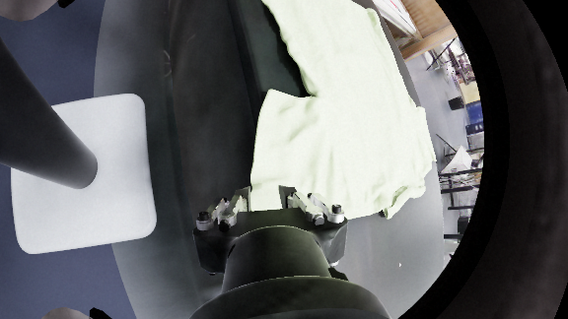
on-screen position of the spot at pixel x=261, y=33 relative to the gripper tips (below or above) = above
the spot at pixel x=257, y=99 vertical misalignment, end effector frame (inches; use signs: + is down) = -4.0
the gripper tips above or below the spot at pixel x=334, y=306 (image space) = above
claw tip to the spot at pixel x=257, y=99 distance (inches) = 5.0
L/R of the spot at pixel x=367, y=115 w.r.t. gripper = right
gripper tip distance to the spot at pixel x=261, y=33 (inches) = 9.6
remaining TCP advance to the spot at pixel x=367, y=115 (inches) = 6.4
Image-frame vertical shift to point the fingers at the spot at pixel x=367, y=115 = up
